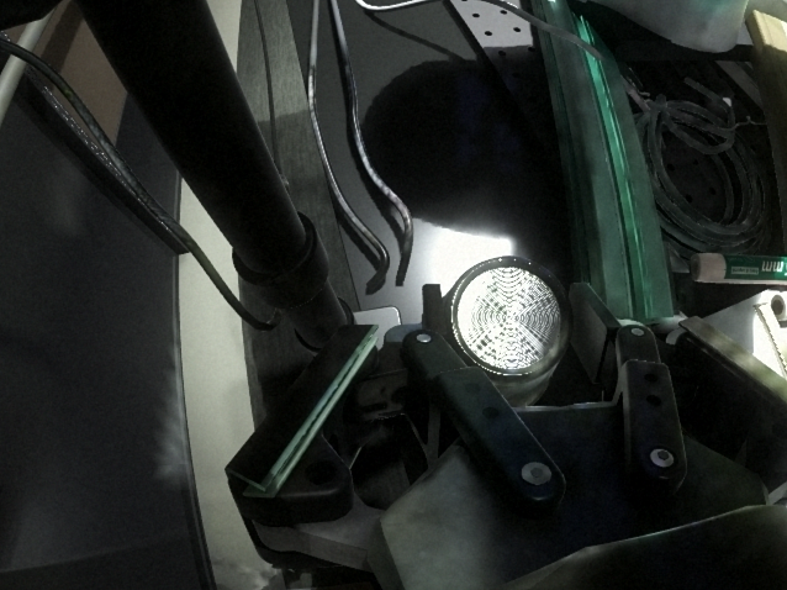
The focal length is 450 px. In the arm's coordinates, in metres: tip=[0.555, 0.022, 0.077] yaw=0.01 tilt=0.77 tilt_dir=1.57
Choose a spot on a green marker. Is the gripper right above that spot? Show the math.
Green marker: at (739, 265)
Where the gripper would land: (478, 340)
Gap right in the picture ≈ 0.149 m
Gap up in the picture ≈ 0.028 m
Picture right, in the arm's axes = (cos(yaw), sin(yaw)) = (cos(0.01), sin(0.01)) = (1.000, 0.010)
Picture up, in the arm's axes = (-sin(yaw), cos(yaw)) = (-0.010, 1.000)
Move = gap right × picture right + gap up × picture up = 0.149 × (1.000, 0.010) + 0.028 × (-0.010, 1.000) = (0.149, 0.029) m
New position = tip + move = (0.555, 0.022) + (0.149, 0.029) = (0.704, 0.051) m
Distance to move = √(0.149² + 0.029²) = 0.152 m
Lined up (within 0.02 m)? 0.152 ≥ 0.02, so no
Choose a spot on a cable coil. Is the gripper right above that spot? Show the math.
Cable coil: at (758, 222)
Where the gripper would land: (478, 340)
Gap right in the picture ≈ 0.196 m
Gap up in the picture ≈ 0.066 m
Picture right, in the arm's axes = (cos(yaw), sin(yaw)) = (cos(0.01), sin(0.01)) = (1.000, 0.010)
Picture up, in the arm's axes = (-sin(yaw), cos(yaw)) = (-0.010, 1.000)
Move = gap right × picture right + gap up × picture up = 0.196 × (1.000, 0.010) + 0.066 × (-0.010, 1.000) = (0.195, 0.068) m
New position = tip + move = (0.555, 0.022) + (0.195, 0.068) = (0.750, 0.090) m
Distance to move = √(0.195² + 0.068²) = 0.207 m
Lined up (within 0.02 m)? 0.207 ≥ 0.02, so no
